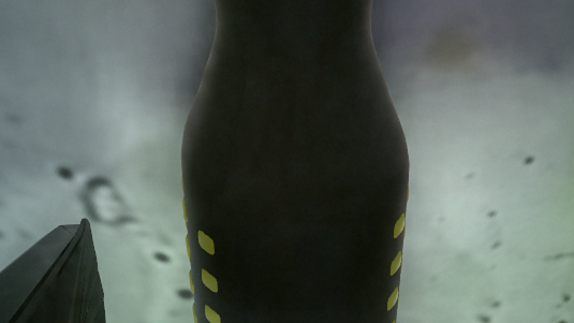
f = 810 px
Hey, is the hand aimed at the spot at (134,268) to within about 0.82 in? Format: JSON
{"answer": false}
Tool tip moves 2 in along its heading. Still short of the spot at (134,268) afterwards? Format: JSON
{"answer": false}
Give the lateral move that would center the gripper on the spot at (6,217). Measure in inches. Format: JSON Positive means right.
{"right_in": -1.8}
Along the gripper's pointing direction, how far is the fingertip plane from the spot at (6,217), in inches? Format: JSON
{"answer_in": 0.5}
